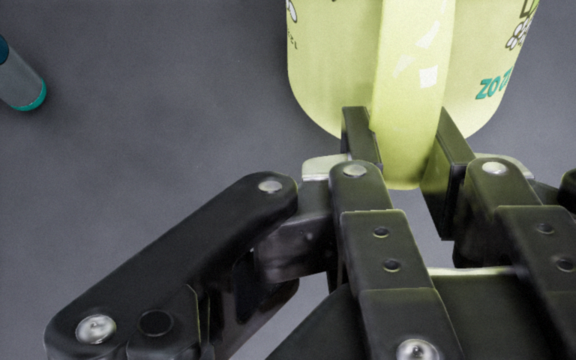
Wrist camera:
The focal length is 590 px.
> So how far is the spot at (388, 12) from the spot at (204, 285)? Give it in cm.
7.9 centimetres
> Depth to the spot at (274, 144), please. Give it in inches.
9.6 inches
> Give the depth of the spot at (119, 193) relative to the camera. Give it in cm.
23.7 centimetres
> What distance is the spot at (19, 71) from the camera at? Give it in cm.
21.7 centimetres
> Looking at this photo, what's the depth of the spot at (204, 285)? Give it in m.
0.101 metres
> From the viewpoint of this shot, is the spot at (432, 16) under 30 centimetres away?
yes
